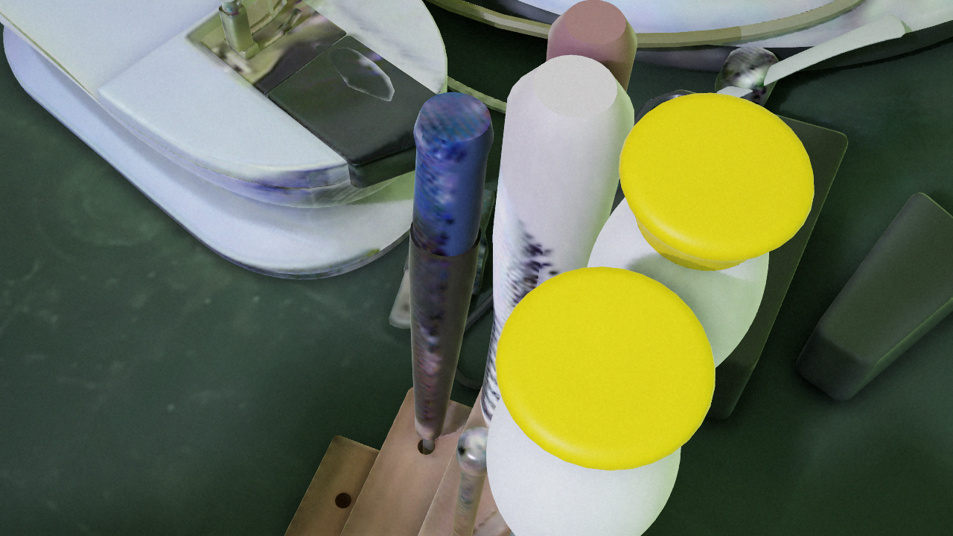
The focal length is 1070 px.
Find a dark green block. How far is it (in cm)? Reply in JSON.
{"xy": [894, 298], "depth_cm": 26.3}
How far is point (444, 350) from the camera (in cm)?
17.3
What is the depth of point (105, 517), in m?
0.25
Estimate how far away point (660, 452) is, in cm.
6.8
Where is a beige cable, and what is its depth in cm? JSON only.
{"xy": [645, 37], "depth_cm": 29.5}
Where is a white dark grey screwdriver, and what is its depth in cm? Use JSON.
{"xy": [617, 408], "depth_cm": 6.9}
